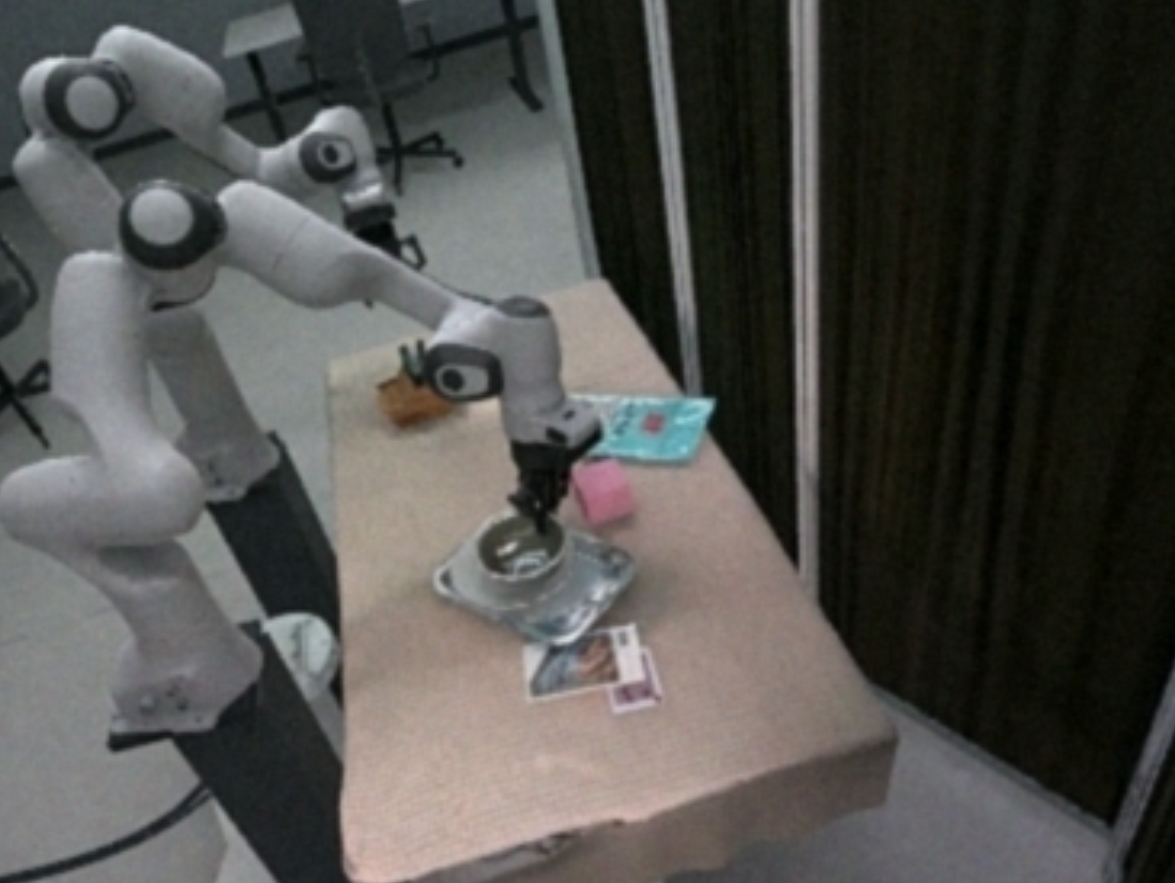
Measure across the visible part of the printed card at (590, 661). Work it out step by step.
True size: about 14.5 cm
Edge pixels: (526, 674), (638, 652)
Size in the image = sqrt((638 - 526)^2 + (674 - 652)^2) = 114 px
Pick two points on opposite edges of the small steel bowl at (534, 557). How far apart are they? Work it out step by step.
True size: about 12.9 cm
Edge pixels: (475, 546), (564, 554)
Size in the image = sqrt((564 - 475)^2 + (554 - 546)^2) = 89 px
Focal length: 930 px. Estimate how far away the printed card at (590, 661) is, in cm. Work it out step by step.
Depth = focal length * true size / size in the image = 930 * 14.5 / 114 = 118.3 cm
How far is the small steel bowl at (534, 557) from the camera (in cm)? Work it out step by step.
Depth = focal length * true size / size in the image = 930 * 12.9 / 89 = 134.8 cm
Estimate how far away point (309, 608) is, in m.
1.851
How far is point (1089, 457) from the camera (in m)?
1.162
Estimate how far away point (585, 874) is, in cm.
106.4
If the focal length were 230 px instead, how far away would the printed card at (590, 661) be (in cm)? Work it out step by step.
Depth = focal length * true size / size in the image = 230 * 14.5 / 114 = 29.3 cm
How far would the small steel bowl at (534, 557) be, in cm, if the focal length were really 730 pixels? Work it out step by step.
Depth = focal length * true size / size in the image = 730 * 12.9 / 89 = 105.8 cm
